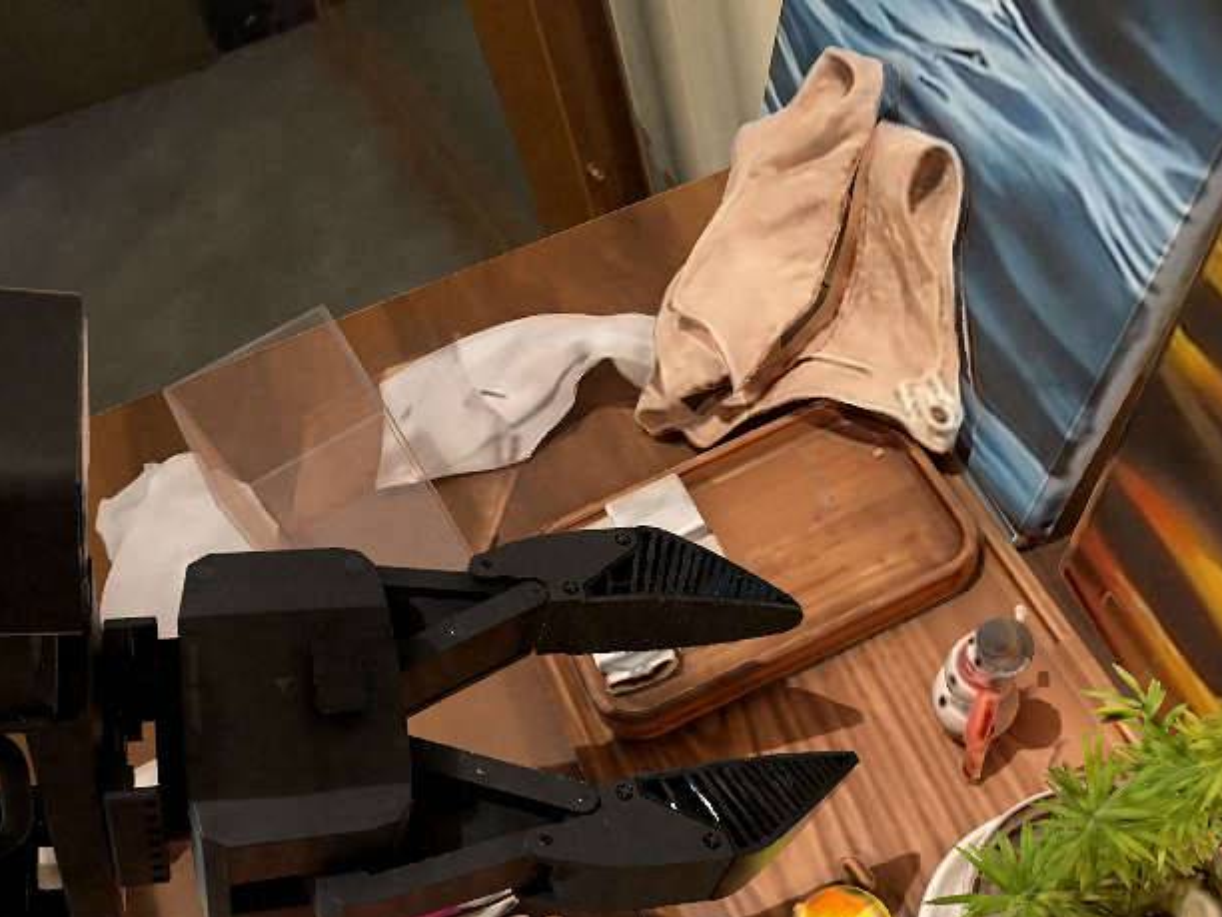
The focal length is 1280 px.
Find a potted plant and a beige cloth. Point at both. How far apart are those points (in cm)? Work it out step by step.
Potted plant: at (1103, 902), depth: about 34.8 cm
Beige cloth: at (873, 260), depth: about 50.2 cm
Offset in the image plane: about 21.6 cm
Depth offset = 50.2 - 34.8 = 15.4 cm
Straight-line distance = sqrt(offset in the image plane^2 + depth offset^2) = sqrt(21.6^2 + 15.4^2) = 26.5 cm
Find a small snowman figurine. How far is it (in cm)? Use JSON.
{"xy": [975, 708], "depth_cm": 40.0}
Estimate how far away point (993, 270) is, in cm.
44.7
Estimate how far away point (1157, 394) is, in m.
0.39
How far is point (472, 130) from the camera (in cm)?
184.7
